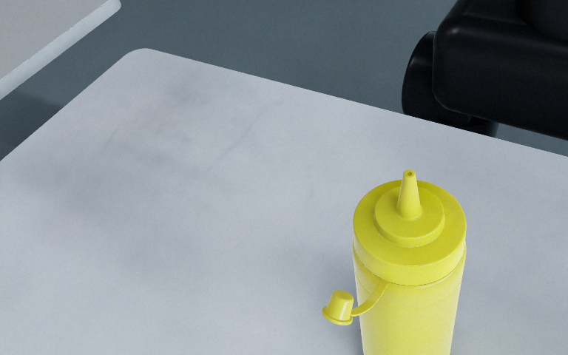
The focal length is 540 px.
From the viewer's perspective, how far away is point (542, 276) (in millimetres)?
442

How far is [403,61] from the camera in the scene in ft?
6.102

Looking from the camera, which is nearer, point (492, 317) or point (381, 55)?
point (492, 317)

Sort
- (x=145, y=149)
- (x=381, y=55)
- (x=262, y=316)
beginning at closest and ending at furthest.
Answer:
(x=262, y=316)
(x=145, y=149)
(x=381, y=55)

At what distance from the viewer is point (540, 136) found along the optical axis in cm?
153.5

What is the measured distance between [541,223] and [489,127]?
26.0 cm

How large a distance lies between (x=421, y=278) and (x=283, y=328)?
19.1cm

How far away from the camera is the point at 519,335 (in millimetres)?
413

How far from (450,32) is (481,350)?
1.139 ft

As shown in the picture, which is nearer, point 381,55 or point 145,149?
point 145,149

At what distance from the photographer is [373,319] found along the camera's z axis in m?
0.336

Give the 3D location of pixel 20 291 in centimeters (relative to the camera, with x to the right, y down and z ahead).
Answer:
(-25.1, 10.8, 51.5)

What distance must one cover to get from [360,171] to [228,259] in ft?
0.529

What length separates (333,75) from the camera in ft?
6.127

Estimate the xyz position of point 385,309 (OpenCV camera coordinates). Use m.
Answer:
(0.059, 0.077, 0.315)

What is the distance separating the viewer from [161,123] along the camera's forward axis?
65.1 cm

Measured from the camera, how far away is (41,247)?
1.799ft

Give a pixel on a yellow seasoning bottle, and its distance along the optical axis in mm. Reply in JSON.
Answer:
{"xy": [421, 321], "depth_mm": 317}
